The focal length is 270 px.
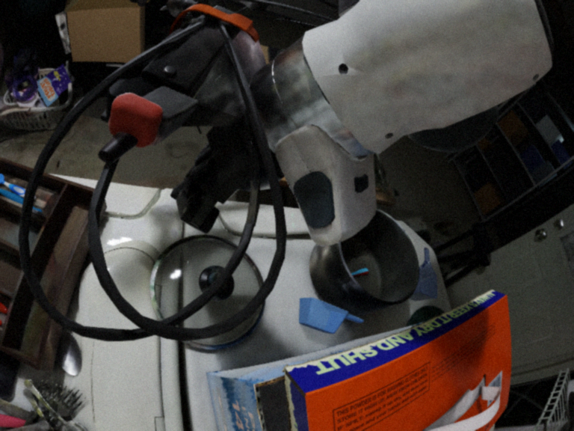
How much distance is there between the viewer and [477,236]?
155.5 centimetres

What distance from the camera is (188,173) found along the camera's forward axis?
10.45 inches

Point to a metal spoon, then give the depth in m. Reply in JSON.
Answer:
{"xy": [72, 352], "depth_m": 0.270}

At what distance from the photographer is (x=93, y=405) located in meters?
0.244

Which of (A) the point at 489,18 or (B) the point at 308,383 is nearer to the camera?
(A) the point at 489,18

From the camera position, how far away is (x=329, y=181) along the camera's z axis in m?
0.141

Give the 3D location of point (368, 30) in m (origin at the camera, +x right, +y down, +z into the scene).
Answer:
(0.037, -0.084, 0.099)

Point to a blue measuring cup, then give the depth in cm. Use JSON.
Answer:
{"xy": [323, 322], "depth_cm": 42.6}

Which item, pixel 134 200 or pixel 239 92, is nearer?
pixel 239 92

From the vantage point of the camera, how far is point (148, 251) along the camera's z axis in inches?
15.49

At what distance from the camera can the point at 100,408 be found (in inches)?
9.75

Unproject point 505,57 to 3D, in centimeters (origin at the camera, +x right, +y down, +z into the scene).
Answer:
(9.2, -6.6, 7.3)

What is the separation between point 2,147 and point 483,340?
230.1cm

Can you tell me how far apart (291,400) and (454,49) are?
0.594 feet

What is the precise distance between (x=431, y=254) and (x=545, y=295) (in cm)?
118.7

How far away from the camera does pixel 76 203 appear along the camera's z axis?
0.374 meters

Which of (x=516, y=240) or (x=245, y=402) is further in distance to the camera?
(x=516, y=240)

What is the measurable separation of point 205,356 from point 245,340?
0.071m

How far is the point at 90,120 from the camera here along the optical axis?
56.07 inches
